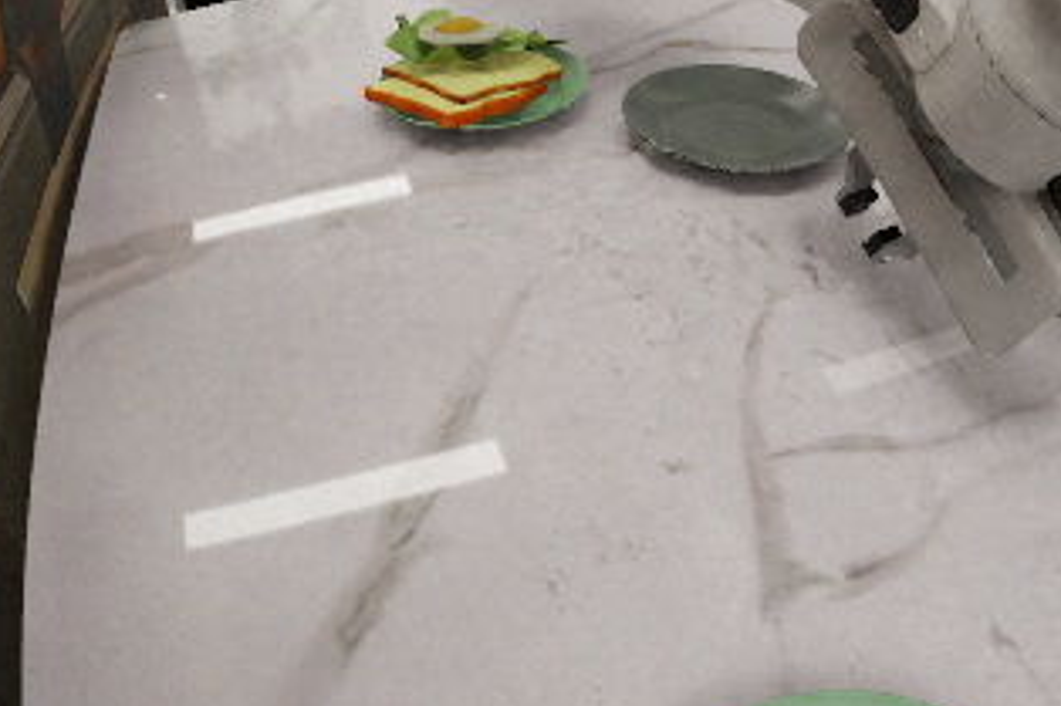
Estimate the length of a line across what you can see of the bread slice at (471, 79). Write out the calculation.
True size ≈ 12.3 cm
Edges: (416, 85), (564, 70)
Size in the image = √((564 - 416)² + (85 - 70)²) = 149 px
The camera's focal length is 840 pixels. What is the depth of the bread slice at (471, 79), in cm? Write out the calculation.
Depth = focal length × true size / size in the image = 840 × 12.3 / 149 = 69.3 cm
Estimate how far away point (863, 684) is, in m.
0.303
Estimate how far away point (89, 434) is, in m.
0.414
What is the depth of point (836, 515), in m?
0.369
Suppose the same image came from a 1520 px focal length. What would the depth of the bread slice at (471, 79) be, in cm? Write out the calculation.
Depth = focal length × true size / size in the image = 1520 × 12.3 / 149 = 125.5 cm
